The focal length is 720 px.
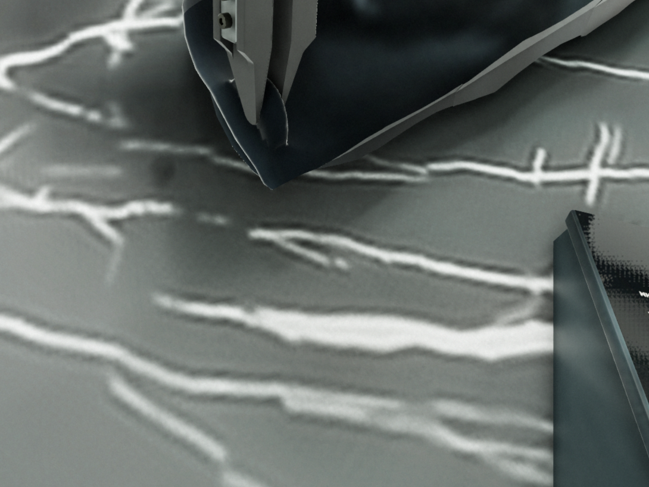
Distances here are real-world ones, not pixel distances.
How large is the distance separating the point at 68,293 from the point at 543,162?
250mm

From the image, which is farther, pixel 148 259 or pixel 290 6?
pixel 148 259

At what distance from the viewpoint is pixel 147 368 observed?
0.297 metres

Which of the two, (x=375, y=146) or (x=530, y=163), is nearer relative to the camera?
(x=375, y=146)

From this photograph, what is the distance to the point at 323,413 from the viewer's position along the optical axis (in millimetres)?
304

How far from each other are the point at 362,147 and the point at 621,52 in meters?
0.207

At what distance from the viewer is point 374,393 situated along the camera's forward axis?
1.027 feet

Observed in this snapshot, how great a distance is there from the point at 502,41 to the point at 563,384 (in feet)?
0.545

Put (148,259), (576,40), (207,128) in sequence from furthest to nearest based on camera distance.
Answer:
(576,40) → (207,128) → (148,259)

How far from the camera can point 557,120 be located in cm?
40.4

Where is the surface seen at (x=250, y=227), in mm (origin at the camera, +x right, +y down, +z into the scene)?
(-35, -8, 336)

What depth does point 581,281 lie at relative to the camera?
328 millimetres

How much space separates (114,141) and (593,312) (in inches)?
9.10

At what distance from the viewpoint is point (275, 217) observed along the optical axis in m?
0.341

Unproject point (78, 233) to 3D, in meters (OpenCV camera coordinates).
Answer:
(-0.109, -0.004, 0.317)

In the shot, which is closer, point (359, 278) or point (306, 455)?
point (306, 455)

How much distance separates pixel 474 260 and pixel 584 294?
0.054 m

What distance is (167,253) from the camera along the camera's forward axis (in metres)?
0.321

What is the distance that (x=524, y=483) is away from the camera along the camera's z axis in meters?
0.309

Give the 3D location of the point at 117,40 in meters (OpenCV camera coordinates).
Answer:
(-0.106, -0.104, 0.367)

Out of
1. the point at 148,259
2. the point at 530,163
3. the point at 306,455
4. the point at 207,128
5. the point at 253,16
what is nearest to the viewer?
the point at 253,16

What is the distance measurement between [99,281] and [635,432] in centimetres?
22.1

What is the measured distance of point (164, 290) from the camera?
31.3cm
